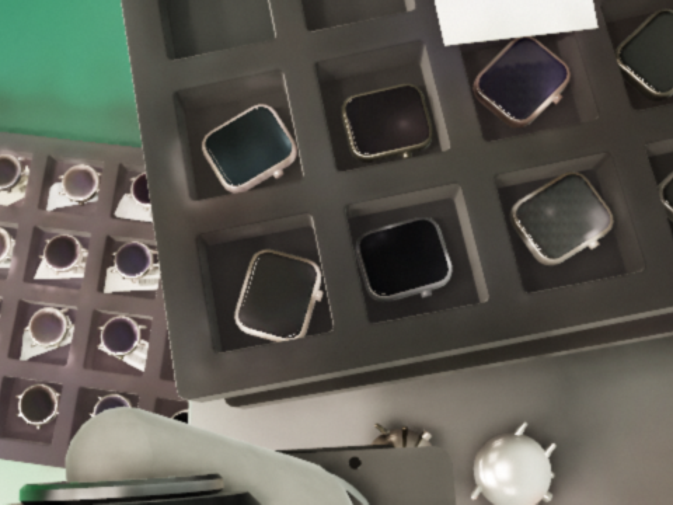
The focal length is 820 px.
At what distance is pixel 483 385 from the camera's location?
1.493ft

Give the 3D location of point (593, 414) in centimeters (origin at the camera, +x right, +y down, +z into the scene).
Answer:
(13.9, 8.8, 45.1)

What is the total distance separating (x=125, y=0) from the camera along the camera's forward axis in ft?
1.401

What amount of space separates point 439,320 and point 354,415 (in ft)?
0.313

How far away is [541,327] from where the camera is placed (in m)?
0.386

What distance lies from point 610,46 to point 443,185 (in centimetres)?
11.0

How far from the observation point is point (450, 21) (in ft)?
1.373

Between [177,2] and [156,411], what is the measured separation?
44.1 cm

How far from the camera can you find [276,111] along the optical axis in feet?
1.446

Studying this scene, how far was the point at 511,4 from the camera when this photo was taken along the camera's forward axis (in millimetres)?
420

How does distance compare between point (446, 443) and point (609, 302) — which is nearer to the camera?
point (609, 302)

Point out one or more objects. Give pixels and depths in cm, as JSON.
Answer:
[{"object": "square watch", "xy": [271, 272], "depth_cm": 40.9}]

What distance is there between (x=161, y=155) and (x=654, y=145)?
0.244 m

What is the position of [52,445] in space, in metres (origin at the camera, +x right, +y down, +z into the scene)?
(-0.269, 0.183, 0.762)

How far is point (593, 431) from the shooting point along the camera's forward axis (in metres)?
0.449

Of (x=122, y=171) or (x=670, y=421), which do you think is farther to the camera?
(x=122, y=171)

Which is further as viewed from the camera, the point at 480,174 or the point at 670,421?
the point at 670,421

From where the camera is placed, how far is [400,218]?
427 millimetres
